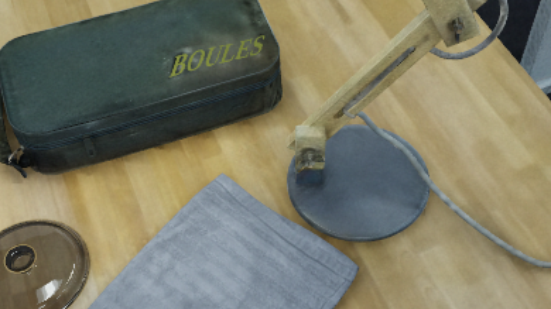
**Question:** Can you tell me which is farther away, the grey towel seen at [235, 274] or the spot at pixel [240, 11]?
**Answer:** the spot at pixel [240, 11]

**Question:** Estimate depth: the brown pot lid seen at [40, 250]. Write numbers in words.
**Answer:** seven hundred thirty-nine millimetres

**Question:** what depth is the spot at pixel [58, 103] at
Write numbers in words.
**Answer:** seven hundred eighty-seven millimetres

